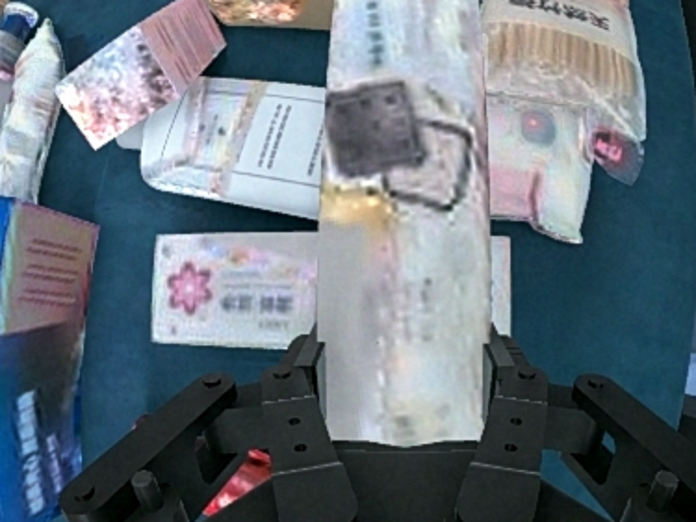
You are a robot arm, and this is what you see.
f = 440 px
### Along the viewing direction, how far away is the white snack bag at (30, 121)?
0.284m

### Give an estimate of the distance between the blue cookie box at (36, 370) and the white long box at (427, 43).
0.285m

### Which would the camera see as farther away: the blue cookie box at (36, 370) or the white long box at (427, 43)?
the blue cookie box

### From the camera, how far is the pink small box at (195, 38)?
0.246m

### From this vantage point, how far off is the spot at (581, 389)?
0.096m

